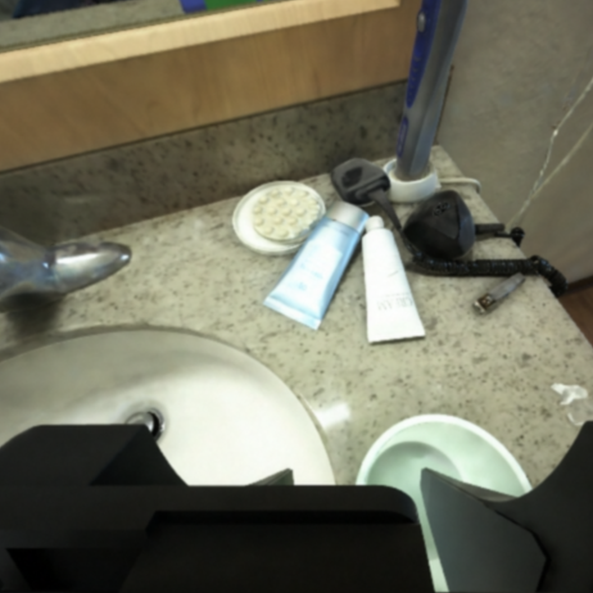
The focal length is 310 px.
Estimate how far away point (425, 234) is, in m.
0.269
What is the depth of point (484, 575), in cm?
8.1
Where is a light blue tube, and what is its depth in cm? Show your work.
Pixel: (300, 285)
Edge pixels: (289, 316), (337, 222)
Span in pixels = √((337 − 289)² + (316 − 222)²) = 106 px
True span ≈ 9.5 cm
Distance = focal length × true span ÷ span in pixels = 310 × 9.5 ÷ 106 = 27.8 cm
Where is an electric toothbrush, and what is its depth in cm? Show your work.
Pixel: (424, 94)
Edge pixels: (408, 80), (445, 88)
Span in pixels = √((445 − 408)² + (88 − 80)²) = 38 px
True span ≈ 2.9 cm
Distance = focal length × true span ÷ span in pixels = 310 × 2.9 ÷ 38 = 23.7 cm
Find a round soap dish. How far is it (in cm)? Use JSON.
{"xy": [248, 236], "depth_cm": 29.9}
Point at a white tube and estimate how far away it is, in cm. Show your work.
Pixel: (384, 293)
Edge pixels: (383, 228), (396, 338)
Span in pixels = √((396 − 383)² + (338 − 228)²) = 111 px
True span ≈ 9.5 cm
Distance = focal length × true span ÷ span in pixels = 310 × 9.5 ÷ 111 = 26.5 cm
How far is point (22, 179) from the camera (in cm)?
25.5
